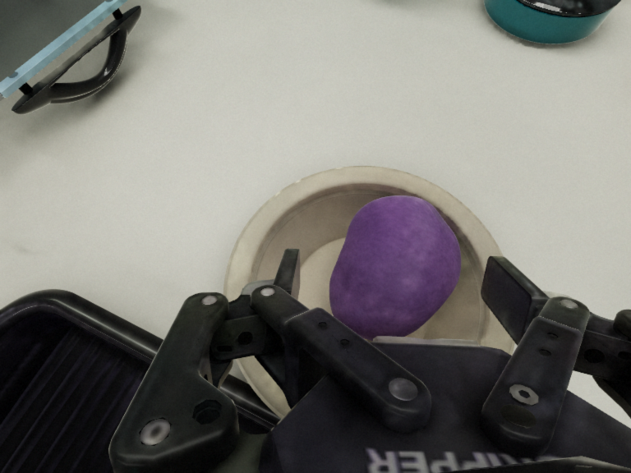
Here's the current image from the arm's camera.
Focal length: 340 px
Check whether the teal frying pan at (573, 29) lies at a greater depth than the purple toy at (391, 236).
Yes

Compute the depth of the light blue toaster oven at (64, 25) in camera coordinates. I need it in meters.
That's 0.271 m.

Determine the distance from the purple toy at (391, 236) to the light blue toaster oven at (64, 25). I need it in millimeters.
309 mm

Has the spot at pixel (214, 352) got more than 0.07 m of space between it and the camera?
Yes

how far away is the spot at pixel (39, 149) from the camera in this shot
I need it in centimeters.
27.9 cm or so.

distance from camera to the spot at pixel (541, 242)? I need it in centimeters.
I'd say 23.6 cm.

